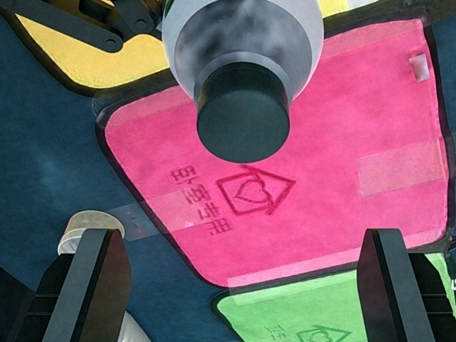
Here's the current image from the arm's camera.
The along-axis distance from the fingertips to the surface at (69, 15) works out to 139 mm.
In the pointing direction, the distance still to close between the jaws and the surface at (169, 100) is 257 mm.
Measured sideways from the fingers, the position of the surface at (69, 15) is 84 mm left.
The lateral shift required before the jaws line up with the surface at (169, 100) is 70 mm left.
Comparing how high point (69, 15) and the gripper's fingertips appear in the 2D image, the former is higher.
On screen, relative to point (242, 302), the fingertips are higher.
